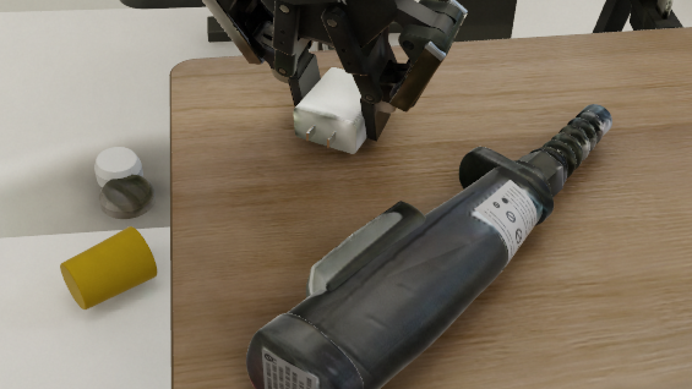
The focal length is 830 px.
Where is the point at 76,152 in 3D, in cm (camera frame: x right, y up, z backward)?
(-50.1, 7.9, -157.9)

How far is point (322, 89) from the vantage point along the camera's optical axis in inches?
18.83

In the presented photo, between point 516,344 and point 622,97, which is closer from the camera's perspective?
point 516,344

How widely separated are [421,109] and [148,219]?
1.022m

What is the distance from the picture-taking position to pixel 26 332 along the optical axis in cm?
126.7

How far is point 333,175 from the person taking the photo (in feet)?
1.505

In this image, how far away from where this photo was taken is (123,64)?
1.802m

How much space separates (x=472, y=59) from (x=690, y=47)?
0.515 ft

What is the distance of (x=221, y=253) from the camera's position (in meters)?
0.414

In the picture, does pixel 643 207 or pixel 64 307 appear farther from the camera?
pixel 64 307

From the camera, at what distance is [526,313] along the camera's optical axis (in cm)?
38.8

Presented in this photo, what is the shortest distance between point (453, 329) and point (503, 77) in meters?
0.212

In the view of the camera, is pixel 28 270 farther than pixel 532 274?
Yes

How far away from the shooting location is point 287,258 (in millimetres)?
412

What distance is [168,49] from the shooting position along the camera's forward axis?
184.9cm

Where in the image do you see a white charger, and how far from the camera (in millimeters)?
(341,129), 460 millimeters

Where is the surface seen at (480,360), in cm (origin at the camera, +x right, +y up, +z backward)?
(6.0, -7.3, -36.8)

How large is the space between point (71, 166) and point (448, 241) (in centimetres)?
130.1
